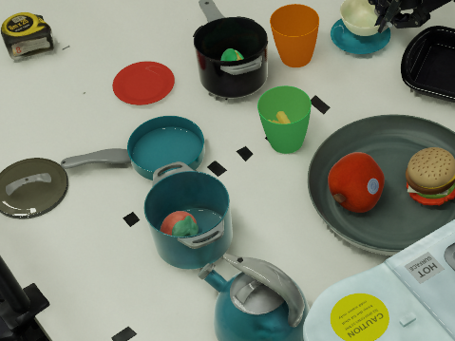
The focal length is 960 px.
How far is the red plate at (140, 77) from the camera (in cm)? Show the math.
Physical size ≈ 10.0 cm
Edge pixels: (112, 88), (174, 77)
Size in pixels = √((174 - 112)² + (88 - 77)²) = 63 px
Distance = focal length · physical size / size in pixels = 960 · 10.0 / 63 = 152.4 cm
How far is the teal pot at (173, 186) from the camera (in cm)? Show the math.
Physical size ≈ 11.7 cm
Edge pixels: (149, 228), (229, 201)
Size in pixels = √((229 - 149)² + (228 - 201)²) = 84 px
Distance = focal length · physical size / size in pixels = 960 · 11.7 / 84 = 133.7 cm
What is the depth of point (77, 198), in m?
1.386
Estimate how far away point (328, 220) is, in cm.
133.6
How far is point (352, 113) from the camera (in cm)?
148.3
